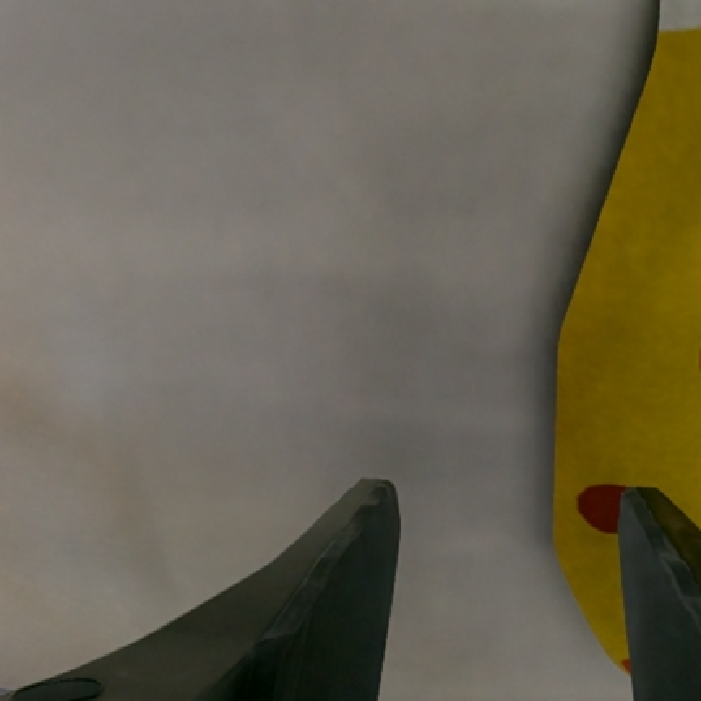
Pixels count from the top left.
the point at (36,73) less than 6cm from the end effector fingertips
No
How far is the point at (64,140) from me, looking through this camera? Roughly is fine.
15cm
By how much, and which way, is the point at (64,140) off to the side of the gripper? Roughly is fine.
7cm left
